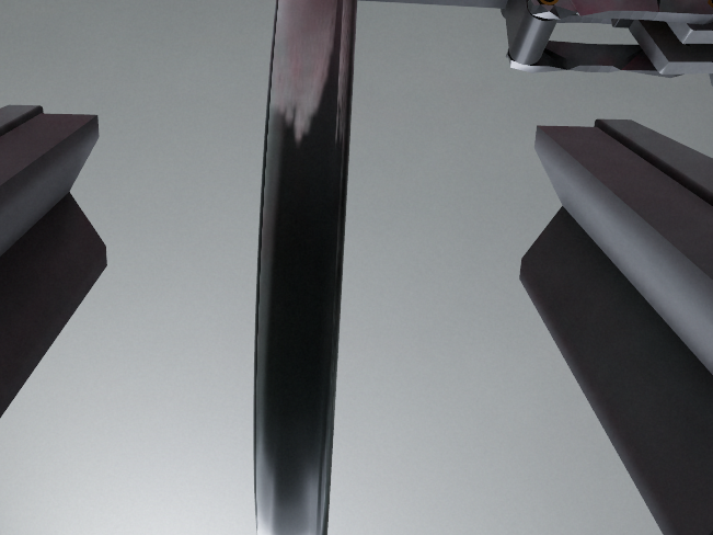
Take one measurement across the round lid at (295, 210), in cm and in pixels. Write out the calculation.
Actual size ≈ 1.5 cm
Opposite edges: (259, 208), (346, 213)
Size in pixels = √((346 - 259)² + (213 - 208)²) = 87 px
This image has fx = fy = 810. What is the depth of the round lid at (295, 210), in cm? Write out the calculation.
Distance from the camera = focal length · actual size / size in pixels = 810 · 1.5 / 87 = 14.0 cm
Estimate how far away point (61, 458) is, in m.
1.646
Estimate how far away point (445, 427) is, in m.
1.352
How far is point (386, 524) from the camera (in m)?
1.437
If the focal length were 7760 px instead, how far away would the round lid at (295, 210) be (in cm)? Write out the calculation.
Distance from the camera = focal length · actual size / size in pixels = 7760 · 1.5 / 87 = 133.8 cm
